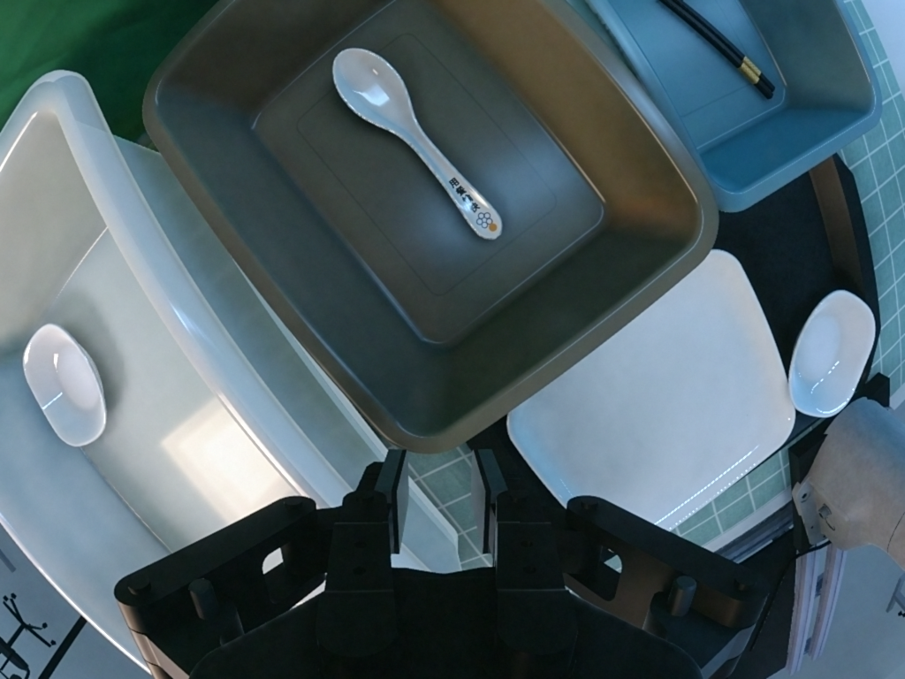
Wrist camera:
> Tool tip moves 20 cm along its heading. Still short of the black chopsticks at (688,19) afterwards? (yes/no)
no
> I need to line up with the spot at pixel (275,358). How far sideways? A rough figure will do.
11 cm to the left
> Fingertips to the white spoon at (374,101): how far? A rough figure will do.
25 cm
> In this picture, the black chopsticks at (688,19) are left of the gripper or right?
right
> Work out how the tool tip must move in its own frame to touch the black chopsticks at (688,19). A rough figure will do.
20 cm to the right; 29 cm up; 12 cm forward
